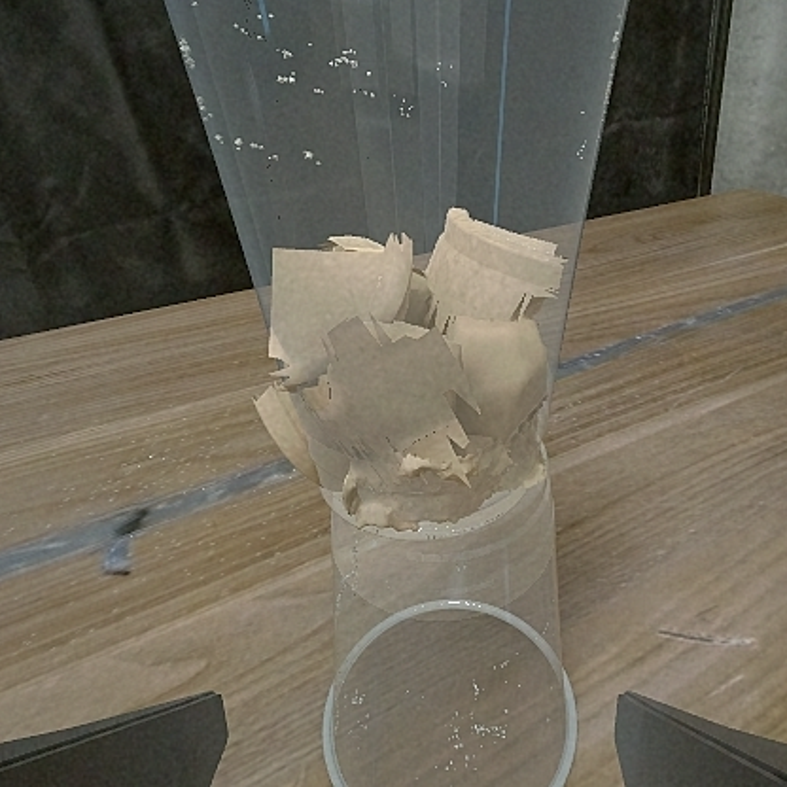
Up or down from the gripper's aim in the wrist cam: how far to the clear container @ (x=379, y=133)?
up by 104 millimeters
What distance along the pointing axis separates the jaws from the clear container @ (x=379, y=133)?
about 10 millimeters
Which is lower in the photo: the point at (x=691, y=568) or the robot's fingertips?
the robot's fingertips
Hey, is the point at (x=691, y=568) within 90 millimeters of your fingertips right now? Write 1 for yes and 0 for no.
0
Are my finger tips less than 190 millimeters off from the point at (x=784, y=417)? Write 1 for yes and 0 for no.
0
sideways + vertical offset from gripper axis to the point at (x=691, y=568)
right by 115 millimeters; down by 95 millimeters
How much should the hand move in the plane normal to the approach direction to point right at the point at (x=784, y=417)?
right by 212 millimeters; down by 75 millimeters
